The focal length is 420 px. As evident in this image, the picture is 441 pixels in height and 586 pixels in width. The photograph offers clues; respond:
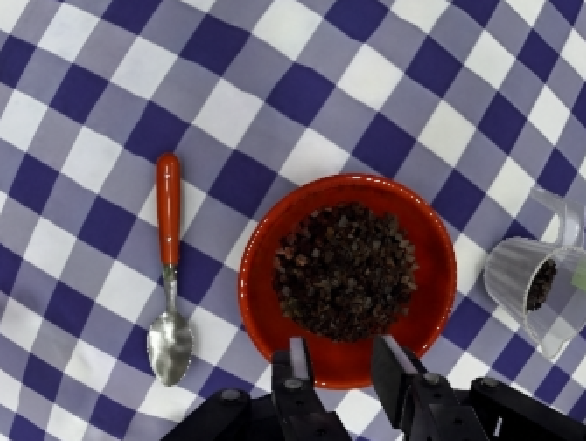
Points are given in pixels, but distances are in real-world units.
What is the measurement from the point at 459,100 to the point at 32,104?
0.369 meters

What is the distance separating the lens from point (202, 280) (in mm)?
338

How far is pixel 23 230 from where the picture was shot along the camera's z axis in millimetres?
318

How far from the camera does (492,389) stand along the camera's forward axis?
110 mm

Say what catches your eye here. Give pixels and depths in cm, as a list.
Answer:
- red handled utensil (175,342): 33.8 cm
- clear plastic container (508,284): 30.3 cm
- coffee beans (291,275): 33.0 cm
- red bowl (347,364): 32.0 cm

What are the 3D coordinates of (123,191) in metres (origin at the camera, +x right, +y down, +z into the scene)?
(-0.139, -0.027, 0.323)

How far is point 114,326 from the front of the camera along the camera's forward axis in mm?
337

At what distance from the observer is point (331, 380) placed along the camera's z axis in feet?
0.990

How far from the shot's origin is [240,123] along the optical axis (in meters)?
0.324

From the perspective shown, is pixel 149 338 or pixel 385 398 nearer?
pixel 385 398

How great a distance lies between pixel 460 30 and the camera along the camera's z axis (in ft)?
1.073

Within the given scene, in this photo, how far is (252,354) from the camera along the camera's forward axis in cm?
35.0

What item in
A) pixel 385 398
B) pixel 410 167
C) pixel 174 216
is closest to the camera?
pixel 385 398

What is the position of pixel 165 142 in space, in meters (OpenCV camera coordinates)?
(-0.102, -0.065, 0.321)

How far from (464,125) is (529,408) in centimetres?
29.0

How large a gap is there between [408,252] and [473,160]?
0.346 feet

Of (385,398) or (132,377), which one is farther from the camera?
(132,377)

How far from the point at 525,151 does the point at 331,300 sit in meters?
0.230
